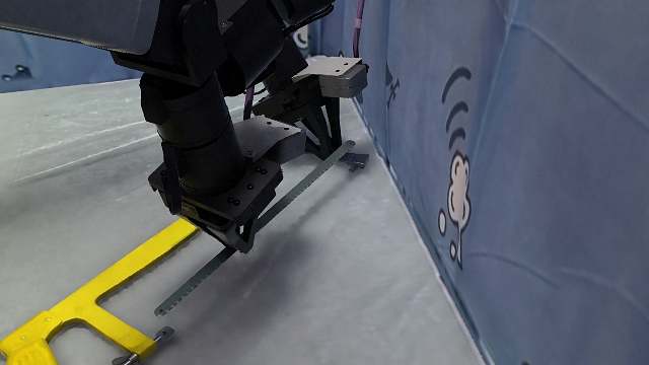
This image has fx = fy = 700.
Measured from the camera, the grey metal saw blade at pixel (310,176) is 744 mm away.
Measured from the camera, the point at (64,310) is 629 mm away.
In terms of distance to the camera, between the point at (214,206) and the point at (130,27) the larger belongs to the point at (214,206).
Measured from the camera, the point at (140,48) is 438 mm away.
The estimated depth of the point at (127,324) from the camera is 613 mm.
The range from the camera to the point at (171,101) is 505 mm.
Looking through the camera, the point at (315,117) is about 792 mm away.
